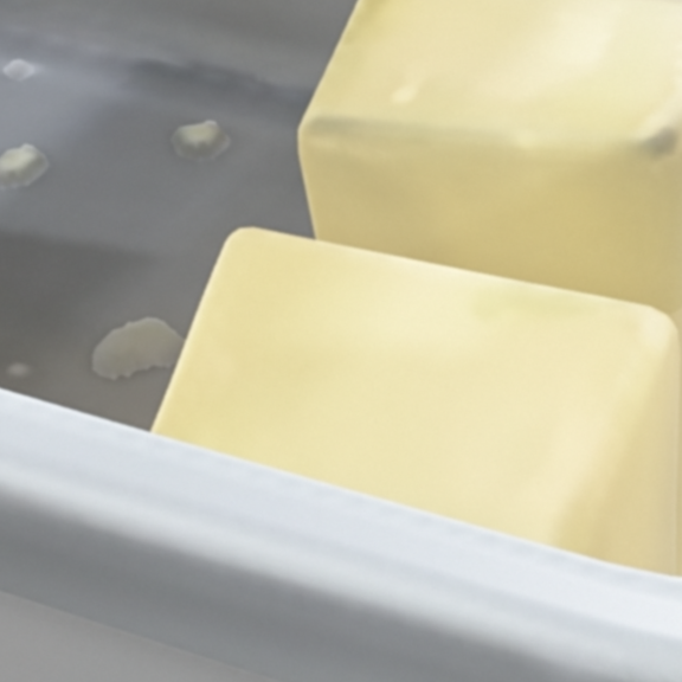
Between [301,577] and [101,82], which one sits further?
[101,82]

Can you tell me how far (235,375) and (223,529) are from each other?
0.418 ft

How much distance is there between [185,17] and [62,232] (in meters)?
0.080

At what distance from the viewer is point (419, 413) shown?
33.2cm

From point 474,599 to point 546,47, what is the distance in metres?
0.225

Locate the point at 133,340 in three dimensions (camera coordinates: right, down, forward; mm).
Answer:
(-42, 0, 492)

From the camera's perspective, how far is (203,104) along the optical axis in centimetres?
57.8

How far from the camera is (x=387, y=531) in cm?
21.4

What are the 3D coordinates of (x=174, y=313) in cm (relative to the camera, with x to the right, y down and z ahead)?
(-3.4, -0.6, 50.7)

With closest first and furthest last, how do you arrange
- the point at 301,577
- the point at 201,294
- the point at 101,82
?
the point at 301,577 < the point at 201,294 < the point at 101,82

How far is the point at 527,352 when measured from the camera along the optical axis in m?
0.341

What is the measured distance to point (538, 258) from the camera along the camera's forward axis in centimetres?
40.2

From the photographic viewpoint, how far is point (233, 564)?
0.213 metres

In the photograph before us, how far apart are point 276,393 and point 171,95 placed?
0.254m

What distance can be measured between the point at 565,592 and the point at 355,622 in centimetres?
1.8

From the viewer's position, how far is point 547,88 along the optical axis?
0.407 metres

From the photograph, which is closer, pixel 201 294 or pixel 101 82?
pixel 201 294

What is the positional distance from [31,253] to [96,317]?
29 millimetres

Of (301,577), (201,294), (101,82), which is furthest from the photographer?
(101,82)

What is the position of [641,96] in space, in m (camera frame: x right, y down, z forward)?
(0.049, -0.040, 0.403)

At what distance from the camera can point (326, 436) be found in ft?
1.082

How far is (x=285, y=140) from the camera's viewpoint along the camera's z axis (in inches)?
22.23
